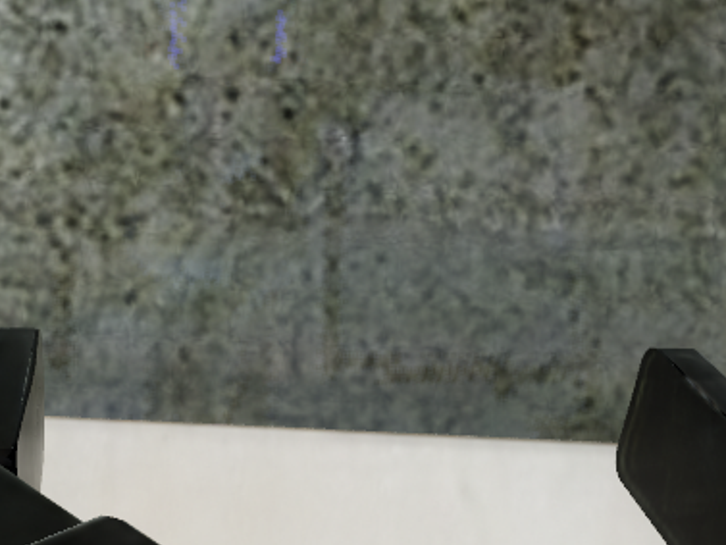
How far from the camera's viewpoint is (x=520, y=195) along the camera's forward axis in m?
0.547

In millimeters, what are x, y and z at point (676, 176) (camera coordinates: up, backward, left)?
(42, -561, -142)

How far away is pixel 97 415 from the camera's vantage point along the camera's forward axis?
1.617ft

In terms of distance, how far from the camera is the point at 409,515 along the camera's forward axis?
0.219 meters

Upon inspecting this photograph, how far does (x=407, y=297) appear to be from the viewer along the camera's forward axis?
0.529 metres

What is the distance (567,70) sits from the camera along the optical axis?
0.561 meters

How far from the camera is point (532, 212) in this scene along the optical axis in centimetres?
54.6

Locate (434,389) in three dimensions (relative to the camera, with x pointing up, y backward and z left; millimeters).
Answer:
(-57, -523, -31)

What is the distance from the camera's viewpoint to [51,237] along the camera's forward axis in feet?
1.654

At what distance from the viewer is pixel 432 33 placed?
55.4 cm

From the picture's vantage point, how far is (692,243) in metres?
0.556
